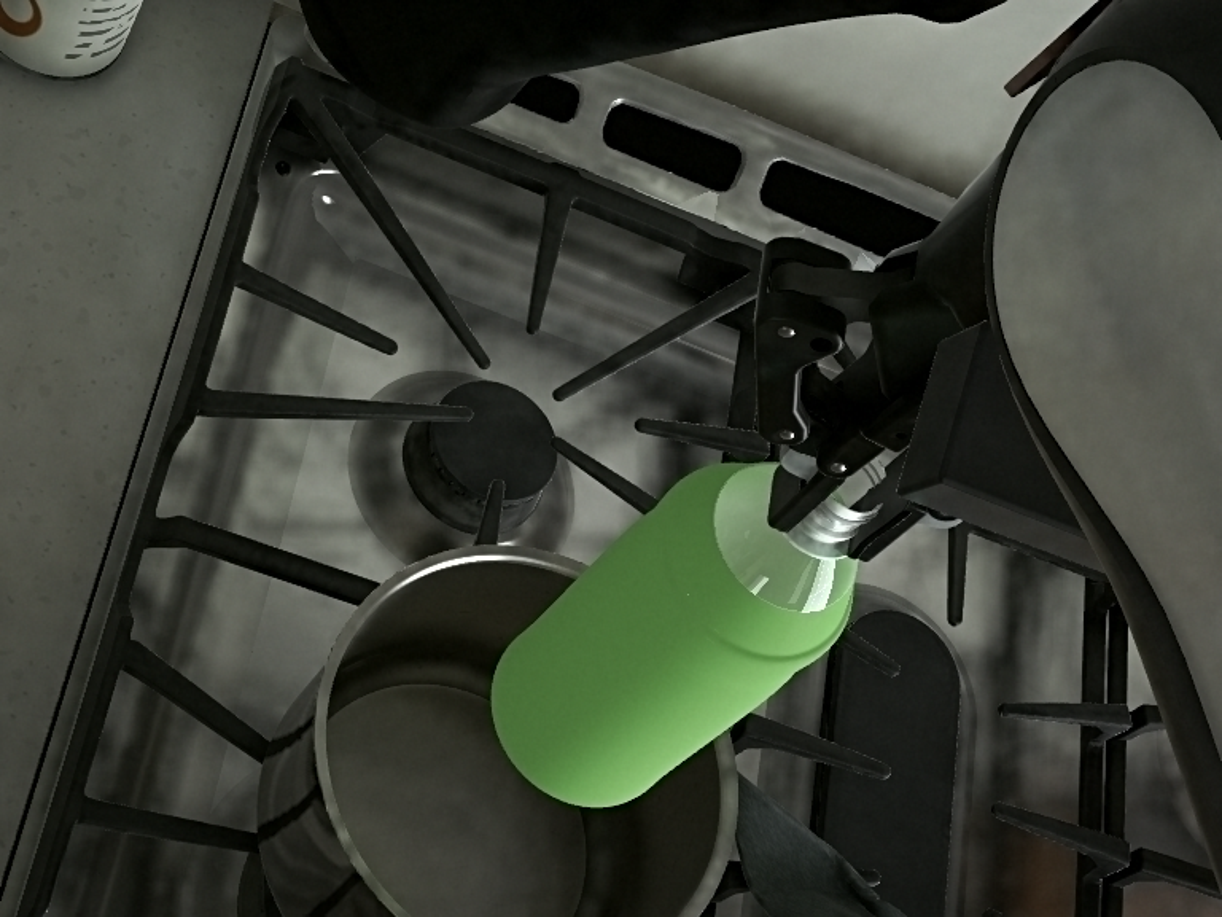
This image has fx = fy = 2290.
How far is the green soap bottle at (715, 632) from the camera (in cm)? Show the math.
Physical size: about 6.9 cm
Endpoints: (622, 533), (772, 693)
Size in pixels = sqrt((772 - 622)^2 + (693 - 533)^2) = 219 px
Depth = focal length * physical size / size in pixels = 2290 * 6.9 / 219 = 72.2 cm
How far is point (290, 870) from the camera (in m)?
0.861
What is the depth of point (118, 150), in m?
1.078
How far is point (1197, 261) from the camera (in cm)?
34.1
